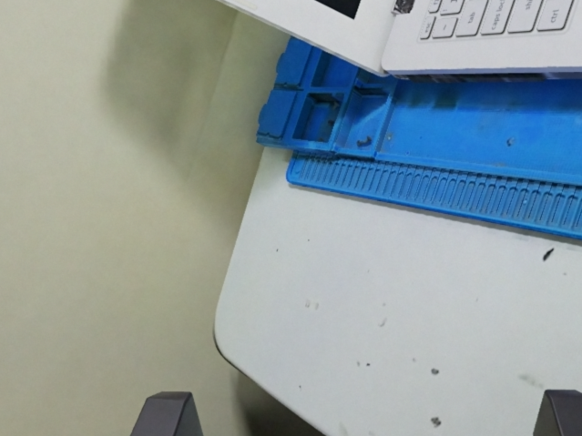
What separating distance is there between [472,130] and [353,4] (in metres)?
0.108

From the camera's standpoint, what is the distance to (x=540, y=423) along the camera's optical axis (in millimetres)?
111

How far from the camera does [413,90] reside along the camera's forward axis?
364 mm

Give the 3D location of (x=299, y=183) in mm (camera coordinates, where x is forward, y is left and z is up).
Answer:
(421, -8, 24)

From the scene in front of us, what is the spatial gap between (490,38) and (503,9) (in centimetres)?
1.5

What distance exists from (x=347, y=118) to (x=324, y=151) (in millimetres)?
26

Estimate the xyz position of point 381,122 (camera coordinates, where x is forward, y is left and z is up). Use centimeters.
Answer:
(37.1, -5.7, 5.9)

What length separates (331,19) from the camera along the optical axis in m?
0.361

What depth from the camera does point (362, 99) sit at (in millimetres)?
398

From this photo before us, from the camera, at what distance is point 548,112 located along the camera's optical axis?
28.5 cm

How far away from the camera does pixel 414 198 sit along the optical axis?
334mm

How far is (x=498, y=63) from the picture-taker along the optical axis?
291 millimetres

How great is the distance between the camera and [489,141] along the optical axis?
30.8 centimetres

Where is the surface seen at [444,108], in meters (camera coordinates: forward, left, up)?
(0.339, -0.090, 0.063)

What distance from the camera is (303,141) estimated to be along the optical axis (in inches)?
16.53
